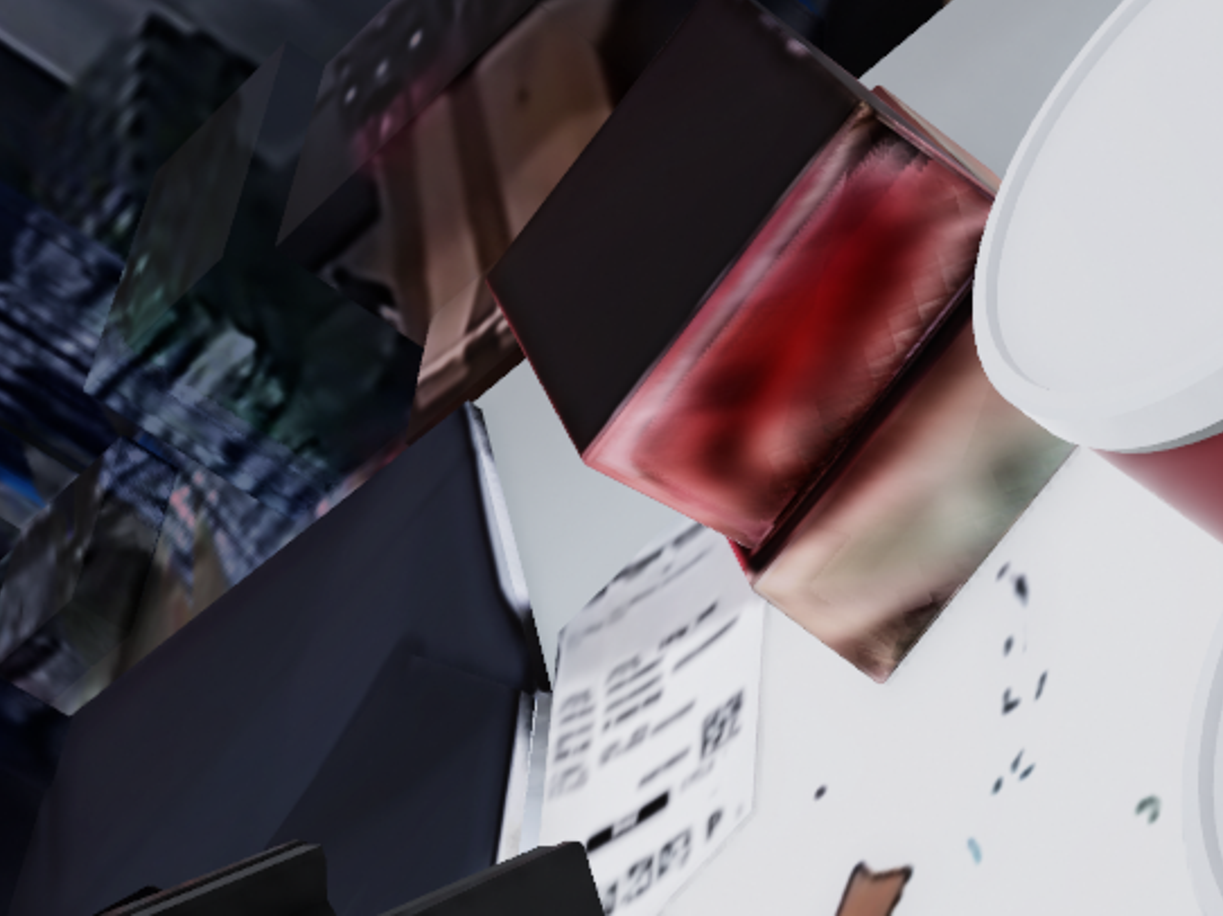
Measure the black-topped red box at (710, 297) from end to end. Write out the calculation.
Physical span ≈ 15.5 cm
Edge pixels: (582, 462), (871, 92)
Span in pixels = √((871 - 582)² + (462 - 92)²) = 469 px
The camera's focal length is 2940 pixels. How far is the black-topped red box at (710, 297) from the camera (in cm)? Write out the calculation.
Depth = focal length · physical span / span in pixels = 2940 · 15.5 / 469 = 97.2 cm
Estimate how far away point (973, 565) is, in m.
1.01
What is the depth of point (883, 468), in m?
0.99
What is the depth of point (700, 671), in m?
1.13
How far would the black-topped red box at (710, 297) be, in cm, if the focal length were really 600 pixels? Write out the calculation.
Depth = focal length · physical span / span in pixels = 600 · 15.5 / 469 = 19.8 cm
